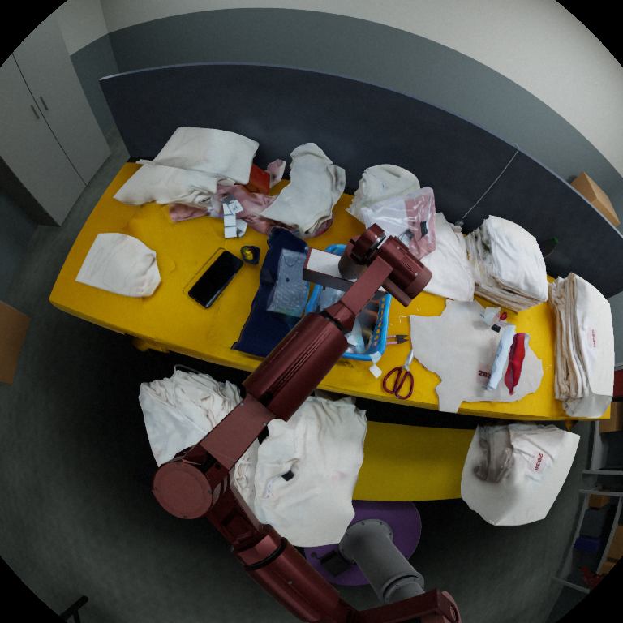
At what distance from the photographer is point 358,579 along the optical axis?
823mm

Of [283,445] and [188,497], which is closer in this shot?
[188,497]

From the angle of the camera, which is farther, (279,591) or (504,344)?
(504,344)

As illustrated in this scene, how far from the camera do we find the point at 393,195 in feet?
2.343

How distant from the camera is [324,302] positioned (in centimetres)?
70.1

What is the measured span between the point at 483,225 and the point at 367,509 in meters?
1.251

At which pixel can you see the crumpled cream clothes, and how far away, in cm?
(167, 178), 76.3 cm

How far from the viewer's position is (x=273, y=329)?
0.657m

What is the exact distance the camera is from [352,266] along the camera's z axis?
39.5 centimetres

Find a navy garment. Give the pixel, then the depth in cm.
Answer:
(251, 341), 64.7 cm

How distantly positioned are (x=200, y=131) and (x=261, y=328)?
733mm

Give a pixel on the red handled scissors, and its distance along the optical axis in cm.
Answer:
(406, 363), 73.0 cm

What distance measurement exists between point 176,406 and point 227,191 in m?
0.686

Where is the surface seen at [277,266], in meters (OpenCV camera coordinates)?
(-0.091, -0.119, 0.710)

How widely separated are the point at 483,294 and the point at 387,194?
47.8cm

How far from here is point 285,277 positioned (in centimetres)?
69.8

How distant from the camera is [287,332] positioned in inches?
25.78

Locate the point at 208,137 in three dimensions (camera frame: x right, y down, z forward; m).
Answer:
(-0.353, -0.593, 0.753)

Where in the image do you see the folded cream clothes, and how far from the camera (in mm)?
(220, 151), 746 mm

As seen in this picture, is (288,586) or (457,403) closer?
(288,586)

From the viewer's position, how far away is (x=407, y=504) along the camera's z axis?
0.979 m
